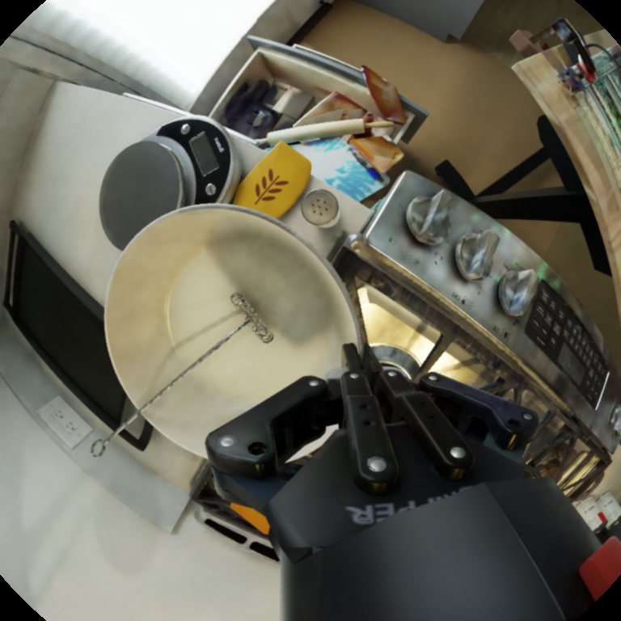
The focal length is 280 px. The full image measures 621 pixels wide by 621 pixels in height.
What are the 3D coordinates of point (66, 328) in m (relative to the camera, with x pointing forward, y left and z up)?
(0.377, 0.446, -0.033)

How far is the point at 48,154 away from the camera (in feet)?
1.013

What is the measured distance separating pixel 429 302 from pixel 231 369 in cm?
22.6

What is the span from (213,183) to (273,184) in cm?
6.9

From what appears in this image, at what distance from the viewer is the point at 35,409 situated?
1.223 feet

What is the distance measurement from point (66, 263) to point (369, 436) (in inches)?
21.47

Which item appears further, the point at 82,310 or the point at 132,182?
the point at 82,310

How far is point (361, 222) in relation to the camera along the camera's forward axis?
0.297 m

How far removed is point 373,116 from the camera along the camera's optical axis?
739 mm

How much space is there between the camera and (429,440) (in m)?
0.073

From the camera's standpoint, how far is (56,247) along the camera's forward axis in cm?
35.6

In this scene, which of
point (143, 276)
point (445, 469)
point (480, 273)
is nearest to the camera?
point (445, 469)

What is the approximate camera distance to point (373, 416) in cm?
8.6

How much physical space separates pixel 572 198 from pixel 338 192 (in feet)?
1.731

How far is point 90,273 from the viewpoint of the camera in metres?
0.359

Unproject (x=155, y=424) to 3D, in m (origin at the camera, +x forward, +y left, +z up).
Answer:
(0.181, 0.119, -0.087)

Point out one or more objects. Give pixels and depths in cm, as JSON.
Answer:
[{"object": "reddish-brown slab", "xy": [390, 101], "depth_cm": 65.6}, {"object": "range knob", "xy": [479, 263], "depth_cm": 24.1}, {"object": "black tray", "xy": [52, 323], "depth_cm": 38.2}]

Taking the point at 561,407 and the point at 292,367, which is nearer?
the point at 292,367
